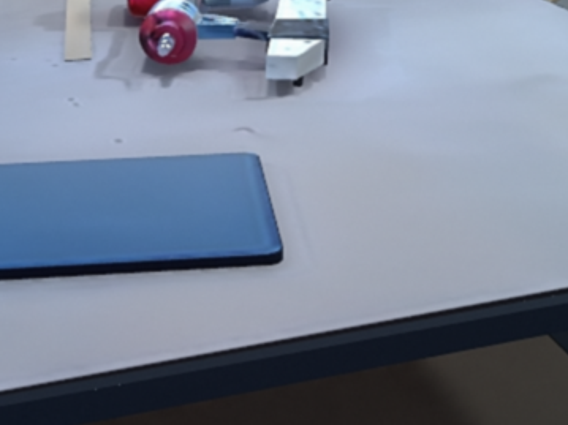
Report the depth value at the blue tablet near (217, 214).
[A] 391 mm [B] 1404 mm [C] 741 mm
=> [C] 741 mm
Report the depth value at the surface at (144, 3).
[A] 611 mm [B] 309 mm [C] 1207 mm [D] 2384 mm
=> [C] 1207 mm
Report the depth value at the surface at (201, 256).
[A] 1368 mm [B] 687 mm
=> [B] 687 mm
Report the depth value at the surface at (143, 185).
[A] 320 mm [B] 786 mm [C] 502 mm
=> [B] 786 mm
Report the depth value at the surface at (206, 209).
[A] 1060 mm [B] 1502 mm [C] 528 mm [D] 748 mm
=> [D] 748 mm
Report the depth value at the surface at (86, 16).
[A] 2306 mm [B] 693 mm [C] 1264 mm [D] 380 mm
=> [C] 1264 mm
